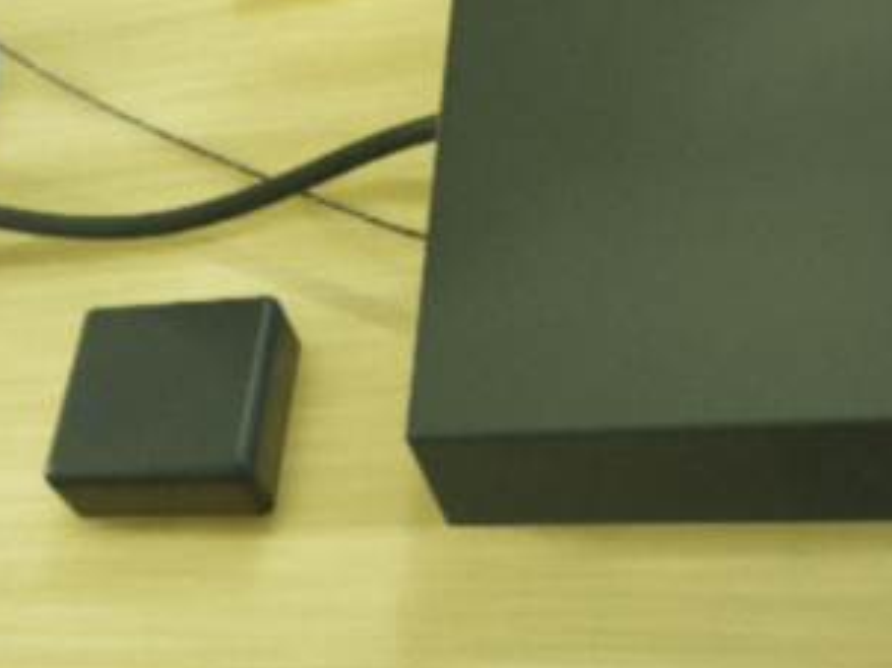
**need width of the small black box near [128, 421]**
Width-wise, the small black box near [128, 421] comes in at 125 millimetres.

